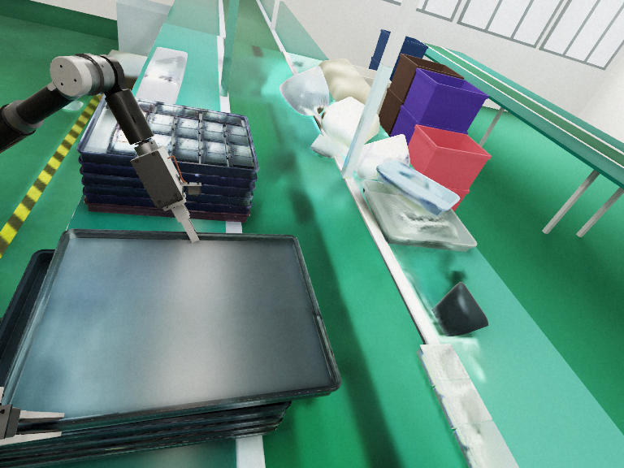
Q: i need the depth for the silvery rectangular block at pixel <207, 129>
A: 102.3cm or so.
Q: The dark blue tray at pixel <97, 180> or the black tray at pixel <162, 290>: which one is farther away from the camera?
A: The dark blue tray is farther.
Q: Which of these two is further from the camera: the point at <327, 389>, the point at <236, 441>?
A: The point at <236, 441> is the farther one.
Q: Between the black tray at pixel <162, 290> and the dark blue tray at pixel <97, 180>, what's the distance?
A: Roughly 43.8cm.
Q: Please report the distance between the lens and the point at <530, 374>.
A: Somewhere near 86.9cm.
